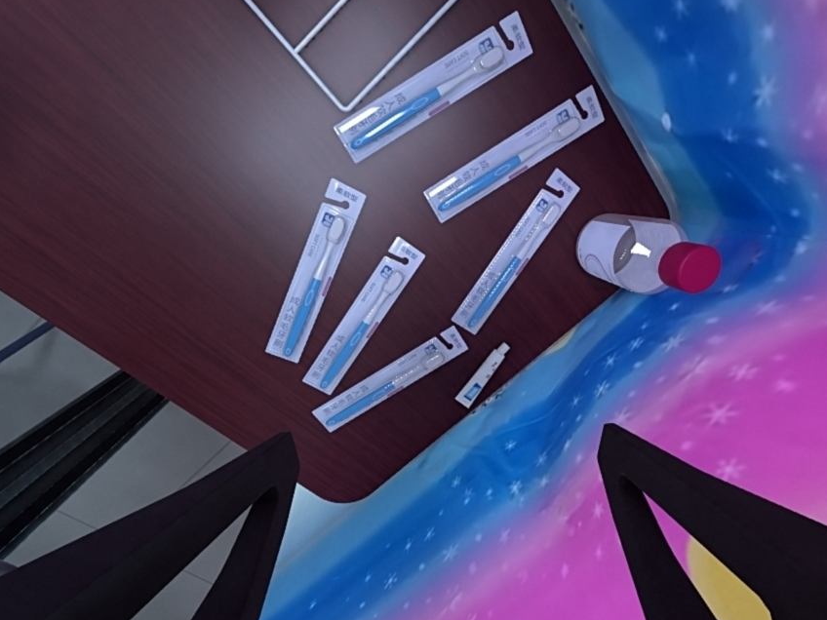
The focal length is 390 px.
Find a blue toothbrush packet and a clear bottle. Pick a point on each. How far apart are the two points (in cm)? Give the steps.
Blue toothbrush packet: at (364, 135), depth ≈ 41.4 cm
Clear bottle: at (644, 242), depth ≈ 39.5 cm
Difference across the image ≈ 30.9 cm
Depth difference = 41.4 - 39.5 = 1.9 cm
Total distance = √(difference across the image² + depth difference²) = √(30.9² + 1.9²) = 31.0 cm
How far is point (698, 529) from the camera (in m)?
0.073
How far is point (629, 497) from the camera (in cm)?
10.3
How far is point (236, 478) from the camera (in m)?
0.083
